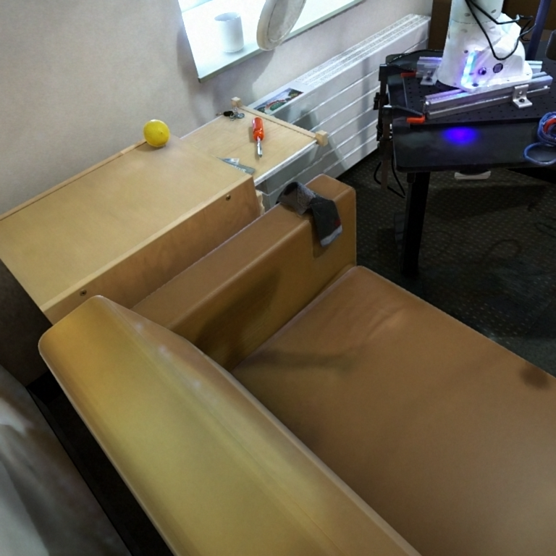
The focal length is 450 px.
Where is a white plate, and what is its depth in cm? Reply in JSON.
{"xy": [282, 17], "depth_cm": 131.4}
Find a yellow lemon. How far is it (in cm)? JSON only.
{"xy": [156, 137], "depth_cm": 119.4}
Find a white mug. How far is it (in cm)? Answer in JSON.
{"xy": [234, 42], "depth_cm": 148.0}
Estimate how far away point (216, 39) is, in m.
1.619
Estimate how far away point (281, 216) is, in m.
1.027
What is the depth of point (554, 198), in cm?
194.0
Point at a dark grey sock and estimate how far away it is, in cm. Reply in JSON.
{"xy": [302, 200], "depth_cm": 100.3}
